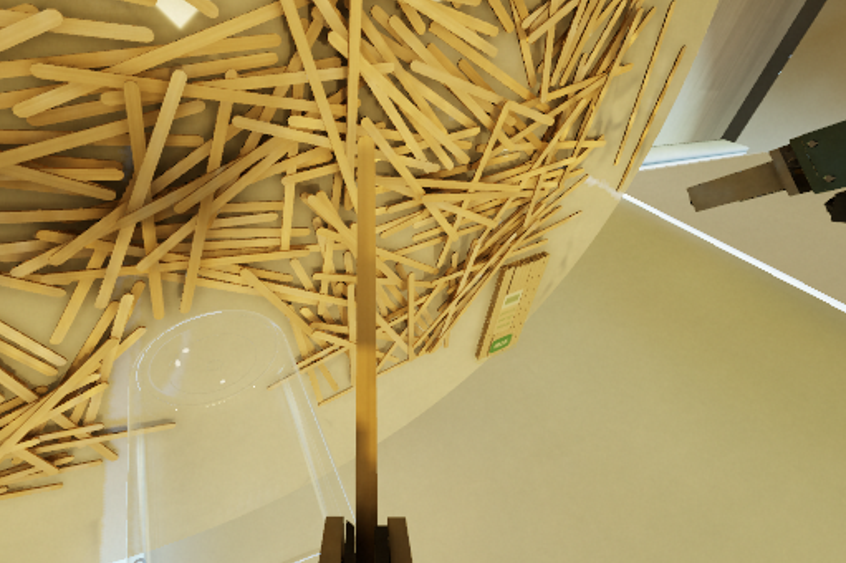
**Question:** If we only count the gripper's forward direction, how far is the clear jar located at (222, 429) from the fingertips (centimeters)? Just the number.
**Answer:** 8.1

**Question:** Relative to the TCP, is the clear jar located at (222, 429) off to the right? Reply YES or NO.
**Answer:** NO.

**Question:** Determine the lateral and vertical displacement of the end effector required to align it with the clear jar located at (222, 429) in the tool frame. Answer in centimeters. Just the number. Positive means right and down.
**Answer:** [-6.8, 4.9]

